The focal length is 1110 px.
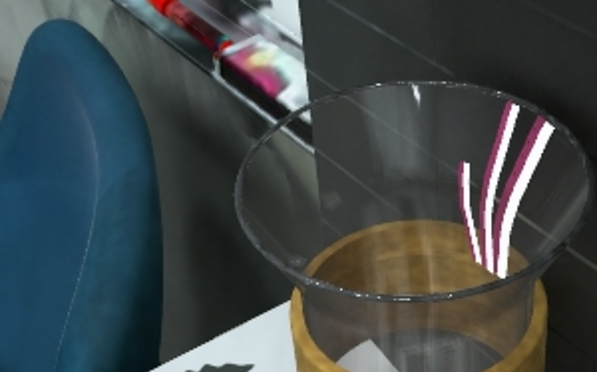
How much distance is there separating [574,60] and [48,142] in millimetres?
843

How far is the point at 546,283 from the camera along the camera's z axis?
45.2 centimetres

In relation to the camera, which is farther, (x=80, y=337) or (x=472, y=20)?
(x=80, y=337)

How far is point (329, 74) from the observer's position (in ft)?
1.75

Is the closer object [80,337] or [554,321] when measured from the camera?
[554,321]

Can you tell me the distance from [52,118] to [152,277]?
1.165 ft

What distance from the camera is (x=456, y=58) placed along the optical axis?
0.44 meters

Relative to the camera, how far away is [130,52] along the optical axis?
1283 mm

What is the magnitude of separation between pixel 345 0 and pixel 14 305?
34.25 inches

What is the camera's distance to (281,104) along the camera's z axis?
81.5 centimetres

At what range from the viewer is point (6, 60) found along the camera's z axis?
178.9 centimetres

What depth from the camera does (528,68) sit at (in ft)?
1.32

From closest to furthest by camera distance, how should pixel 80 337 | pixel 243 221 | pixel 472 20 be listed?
pixel 243 221 < pixel 472 20 < pixel 80 337

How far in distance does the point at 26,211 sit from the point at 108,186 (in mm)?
412

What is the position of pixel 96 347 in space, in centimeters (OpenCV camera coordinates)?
(-13.3, 10.6, 73.5)

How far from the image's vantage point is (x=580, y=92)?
0.39m

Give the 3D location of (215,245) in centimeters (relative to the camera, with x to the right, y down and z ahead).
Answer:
(-9.8, 7.1, 131.9)

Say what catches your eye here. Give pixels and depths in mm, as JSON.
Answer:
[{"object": "marker", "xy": [215, 44], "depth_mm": 903}, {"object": "glass coffee maker", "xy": [438, 231], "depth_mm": 422}]
